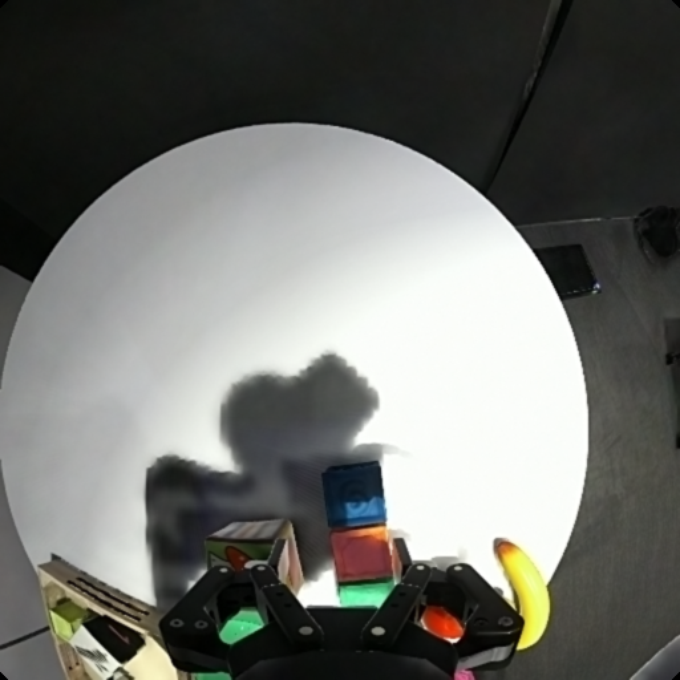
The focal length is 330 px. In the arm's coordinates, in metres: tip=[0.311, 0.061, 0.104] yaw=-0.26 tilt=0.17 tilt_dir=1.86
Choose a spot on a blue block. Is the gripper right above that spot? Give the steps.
Blue block: at (364, 497)
Spot straight below the gripper: (349, 514)
Gap right in the image ≈ 0.013 m
Gap up in the image ≈ 0.016 m
Image right, in the arm's axes = (cos(yaw), sin(yaw)) = (cos(-0.26), sin(-0.26)) = (0.966, -0.257)
Image up, in the arm's axes = (-sin(yaw), cos(yaw)) = (0.257, 0.966)
Move = gap right × image right + gap up × image up = 0.013 × (0.966, -0.257) + 0.016 × (0.257, 0.966) = (0.017, 0.012) m
Goal = tip + move = (0.311, 0.061) + (0.017, 0.012) = (0.328, 0.073) m
Distance to move = √(0.017² + 0.012²) = 0.021 m
Lined up (within 0.02 m)? 0.021 ≥ 0.02, so no
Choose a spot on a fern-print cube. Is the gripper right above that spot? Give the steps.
Fern-print cube: at (121, 638)
Spot straight below the gripper: (349, 514)
Gap right in the image ≈ -0.307 m
Gap up in the image ≈ -0.248 m
Image right, in the arm's axes = (cos(yaw), sin(yaw)) = (cos(-0.26), sin(-0.26)) = (0.966, -0.257)
Image up, in the arm's axes = (-sin(yaw), cos(yaw)) = (0.257, 0.966)
Move = gap right × image right + gap up × image up = -0.307 × (0.966, -0.257) + (-0.248) × (0.257, 0.966) = (-0.360, -0.161) m
Goal = tip + move = (0.311, 0.061) + (-0.360, -0.161) = (-0.049, -0.100) m
Distance to move = √((-0.360)² + (-0.161)²) = 0.394 m
Lined up (within 0.02 m)? 0.394 ≥ 0.02, so no
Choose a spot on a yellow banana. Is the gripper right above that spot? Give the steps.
Yellow banana: at (534, 623)
Spot straight below the gripper: (349, 514)
Gap right in the image ≈ 0.208 m
Gap up in the image ≈ -0.164 m
Image right, in the arm's axes = (cos(yaw), sin(yaw)) = (cos(-0.26), sin(-0.26)) = (0.966, -0.257)
Image up, in the arm's axes = (-sin(yaw), cos(yaw)) = (0.257, 0.966)
Move = gap right × image right + gap up × image up = 0.208 × (0.966, -0.257) + (-0.164) × (0.257, 0.966) = (0.159, -0.212) m
Goal = tip + move = (0.311, 0.061) + (0.159, -0.212) = (0.470, -0.151) m
Distance to move = √(0.159² + (-0.212)²) = 0.265 m
Lined up (within 0.02 m)? 0.265 ≥ 0.02, so no
